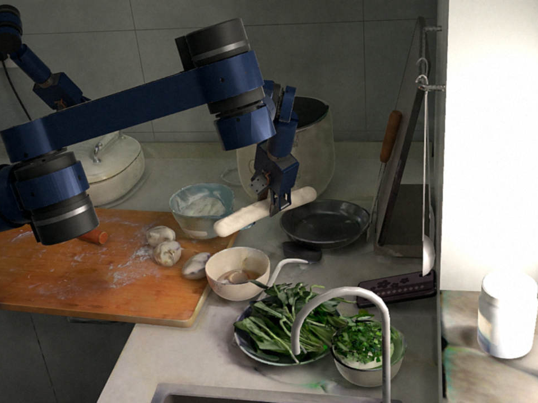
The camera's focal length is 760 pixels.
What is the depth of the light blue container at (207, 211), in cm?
172.5
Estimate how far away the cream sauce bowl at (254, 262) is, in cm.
155.6
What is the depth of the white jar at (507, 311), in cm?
112.7
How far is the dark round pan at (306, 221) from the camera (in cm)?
173.1
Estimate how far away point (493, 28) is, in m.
1.062
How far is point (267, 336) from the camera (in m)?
1.412
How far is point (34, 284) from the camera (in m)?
1.686
